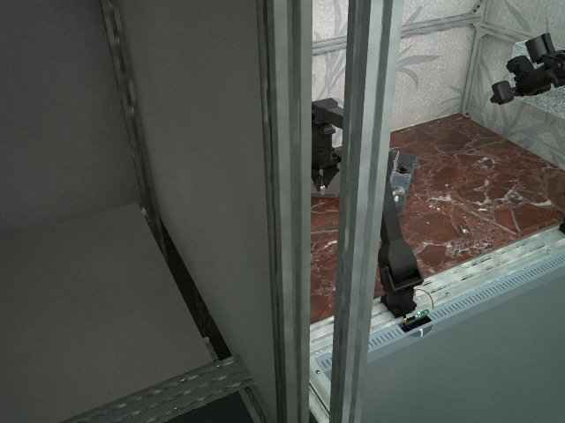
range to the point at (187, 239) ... 1.42 m
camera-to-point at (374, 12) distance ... 0.52 m
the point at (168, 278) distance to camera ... 1.43 m
